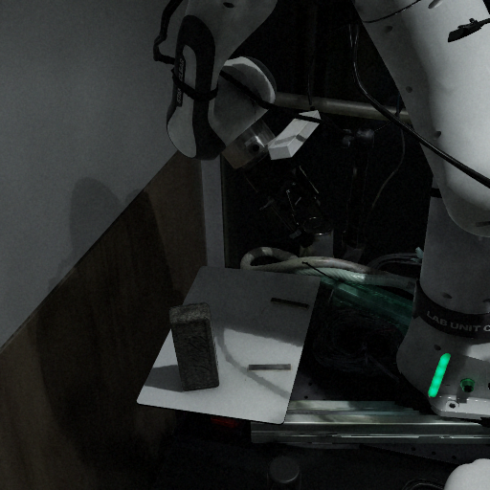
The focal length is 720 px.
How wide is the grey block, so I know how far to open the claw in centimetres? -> ~5.1 cm
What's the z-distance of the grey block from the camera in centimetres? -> ~94.8 cm
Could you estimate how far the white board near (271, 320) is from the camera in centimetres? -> ~106.8 cm
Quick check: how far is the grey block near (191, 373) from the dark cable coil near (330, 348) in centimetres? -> ~22.8 cm
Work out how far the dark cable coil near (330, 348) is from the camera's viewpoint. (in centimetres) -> ~106.4 cm
